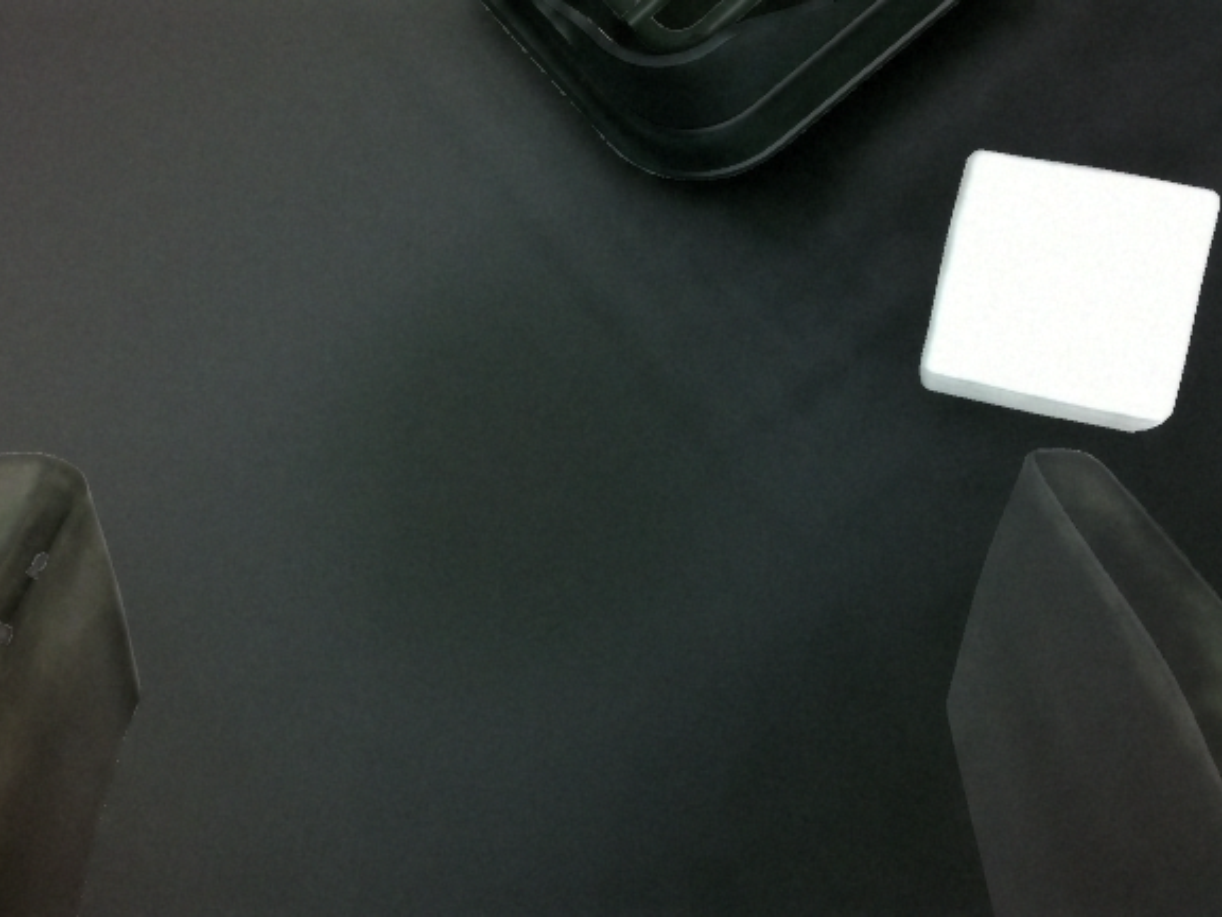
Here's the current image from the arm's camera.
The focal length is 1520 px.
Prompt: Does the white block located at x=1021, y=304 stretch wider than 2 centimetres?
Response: yes

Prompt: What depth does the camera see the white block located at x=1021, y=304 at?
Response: 20.9 centimetres

